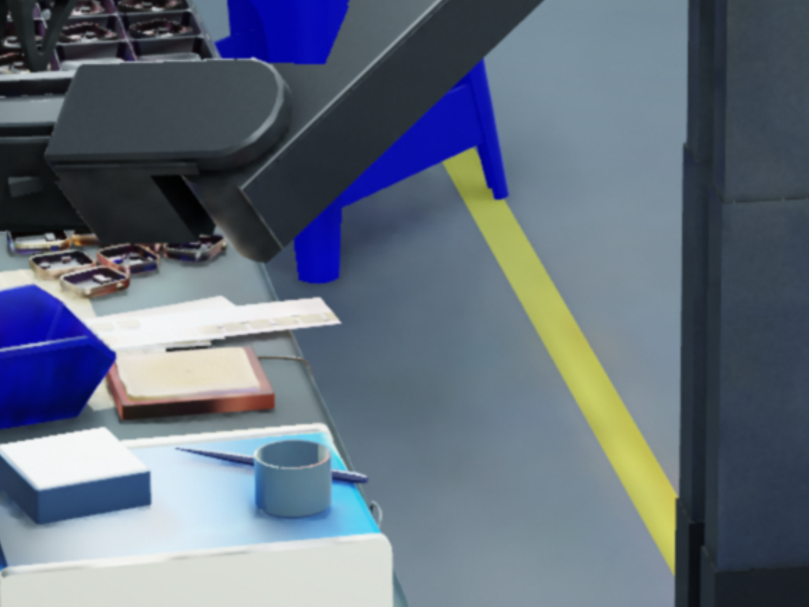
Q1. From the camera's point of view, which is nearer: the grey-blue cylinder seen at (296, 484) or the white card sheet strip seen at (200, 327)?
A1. grey-blue cylinder

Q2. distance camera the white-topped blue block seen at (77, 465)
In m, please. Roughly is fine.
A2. 2.9

